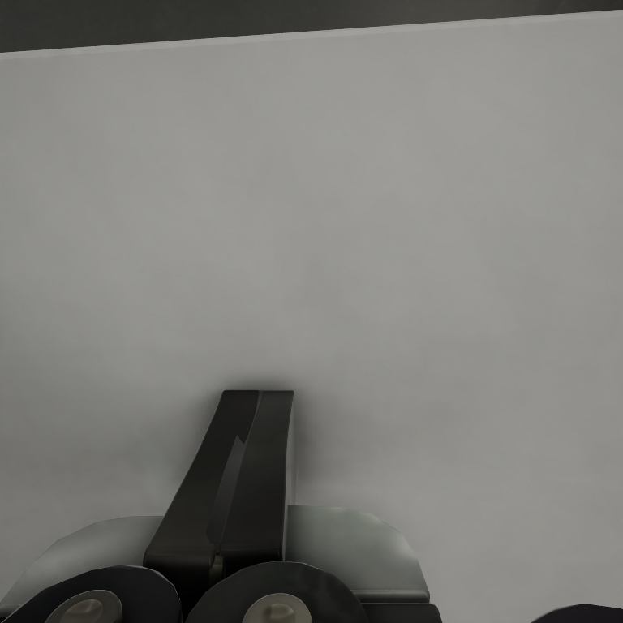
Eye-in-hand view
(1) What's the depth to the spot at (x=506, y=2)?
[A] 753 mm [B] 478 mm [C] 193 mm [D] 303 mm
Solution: [D]
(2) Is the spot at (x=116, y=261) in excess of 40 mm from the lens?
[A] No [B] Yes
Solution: [B]
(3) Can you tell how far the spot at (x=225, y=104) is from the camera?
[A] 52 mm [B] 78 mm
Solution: [A]
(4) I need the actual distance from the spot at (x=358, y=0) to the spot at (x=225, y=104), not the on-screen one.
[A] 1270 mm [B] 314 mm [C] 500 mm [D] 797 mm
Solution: [B]
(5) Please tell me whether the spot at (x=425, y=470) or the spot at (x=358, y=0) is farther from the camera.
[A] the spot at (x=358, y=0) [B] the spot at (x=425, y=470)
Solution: [A]
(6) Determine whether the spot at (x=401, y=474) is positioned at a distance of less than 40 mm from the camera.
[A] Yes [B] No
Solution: [B]
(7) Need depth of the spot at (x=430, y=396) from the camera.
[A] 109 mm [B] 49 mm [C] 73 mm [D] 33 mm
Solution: [C]
